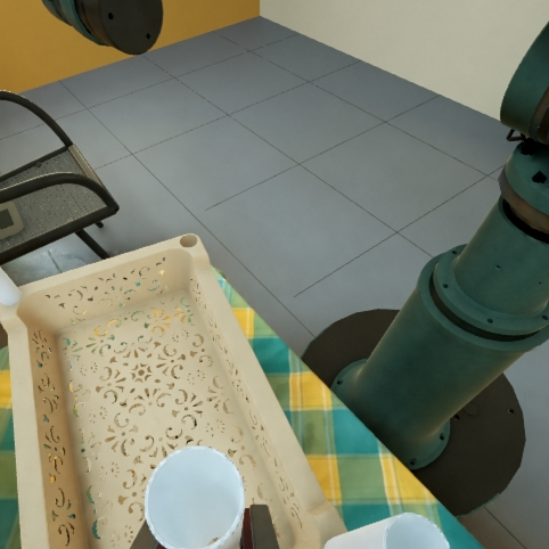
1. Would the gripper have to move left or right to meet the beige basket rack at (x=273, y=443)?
right
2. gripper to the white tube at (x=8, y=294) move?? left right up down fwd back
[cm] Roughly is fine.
left 17 centimetres / up 9 centimetres / forward 18 centimetres
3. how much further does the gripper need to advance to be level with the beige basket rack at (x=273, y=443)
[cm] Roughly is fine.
13 centimetres
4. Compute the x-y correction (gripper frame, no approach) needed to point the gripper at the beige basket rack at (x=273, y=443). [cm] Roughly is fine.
right 3 centimetres / down 1 centimetre
